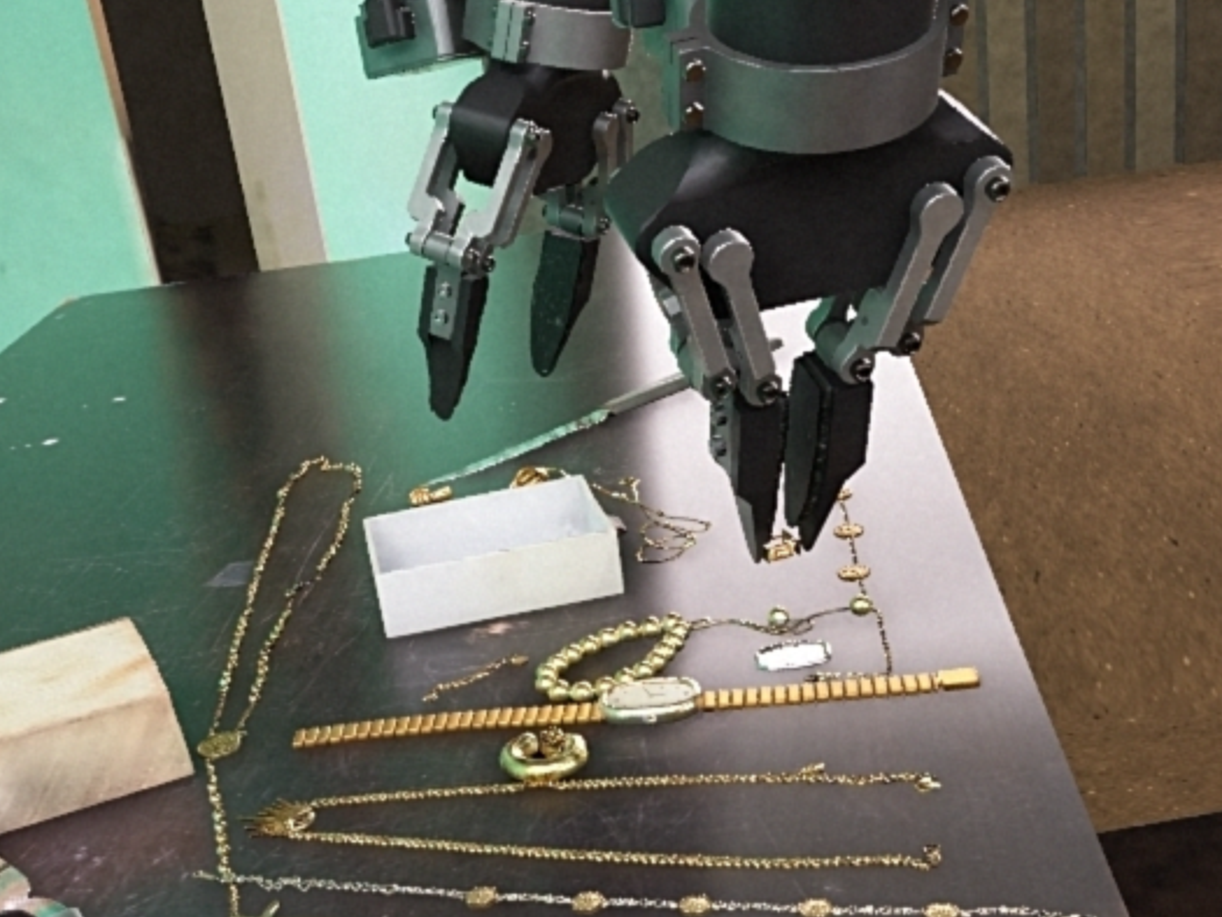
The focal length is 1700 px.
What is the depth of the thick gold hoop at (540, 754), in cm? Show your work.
Physical span ≈ 2.4 cm
Endpoints: (501, 754), (585, 754)
Apparent span = 585 − 501 = 84 px
Distance = focal length × physical span / apparent span = 1700 × 2.4 / 84 = 48.6 cm
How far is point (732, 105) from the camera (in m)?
0.369
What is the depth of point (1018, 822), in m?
0.417
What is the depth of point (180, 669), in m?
0.602
